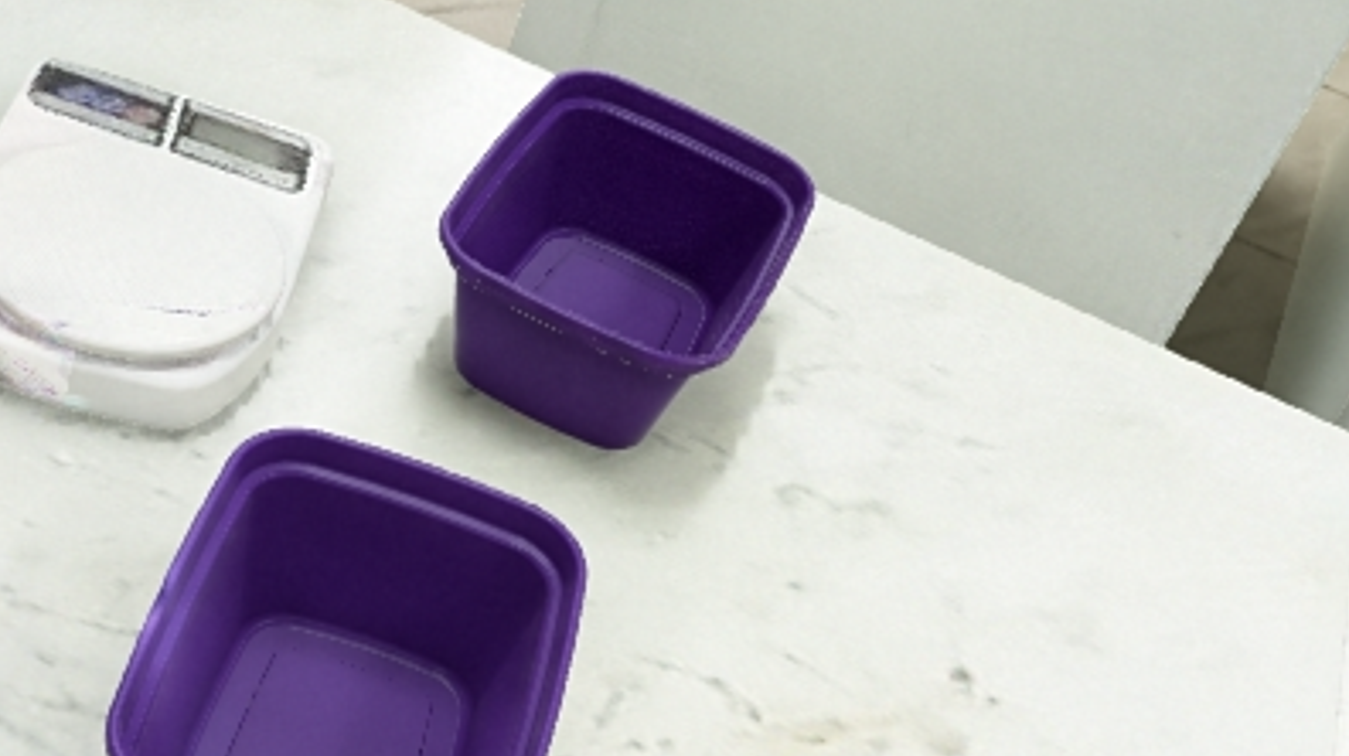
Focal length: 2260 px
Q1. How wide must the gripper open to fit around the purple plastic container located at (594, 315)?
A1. 12.5 centimetres

